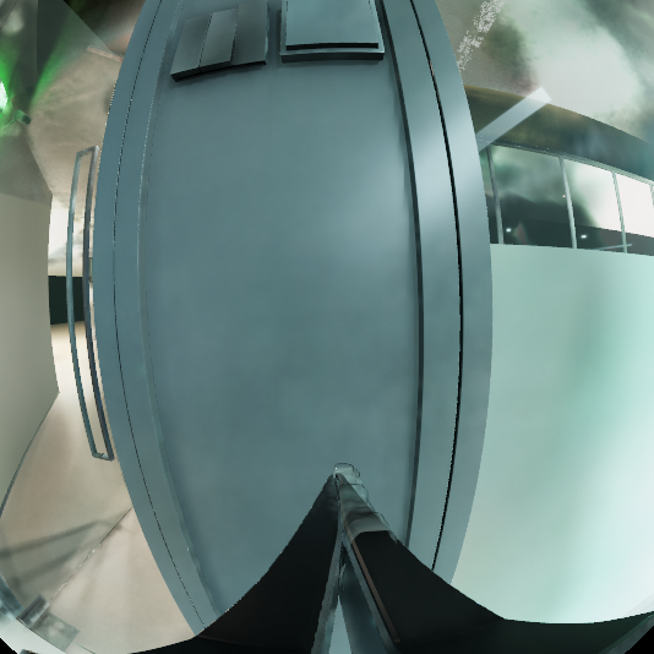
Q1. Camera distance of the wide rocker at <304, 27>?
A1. 17.8 cm

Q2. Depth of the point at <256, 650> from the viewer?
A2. 2.5 cm

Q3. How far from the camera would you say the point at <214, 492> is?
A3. 23.7 cm

